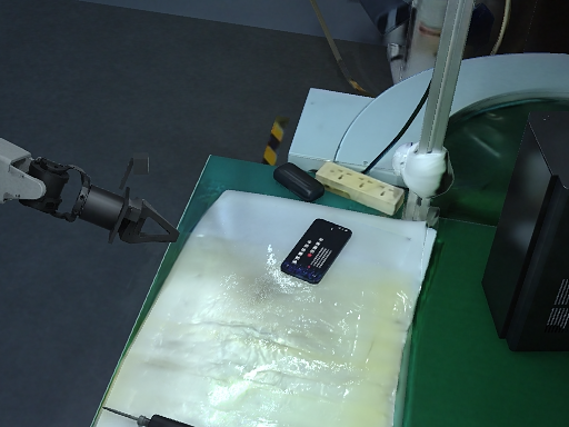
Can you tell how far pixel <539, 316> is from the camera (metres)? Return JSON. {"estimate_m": 1.49}
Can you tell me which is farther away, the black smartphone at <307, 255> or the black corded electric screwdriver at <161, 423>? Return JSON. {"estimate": "black smartphone"}
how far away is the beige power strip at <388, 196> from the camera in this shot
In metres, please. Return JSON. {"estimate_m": 1.75}
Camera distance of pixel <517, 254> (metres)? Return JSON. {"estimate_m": 1.48}
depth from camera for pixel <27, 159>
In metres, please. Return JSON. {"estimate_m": 1.44}
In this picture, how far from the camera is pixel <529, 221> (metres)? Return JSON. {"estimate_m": 1.42}
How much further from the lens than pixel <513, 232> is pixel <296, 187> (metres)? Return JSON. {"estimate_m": 0.28}
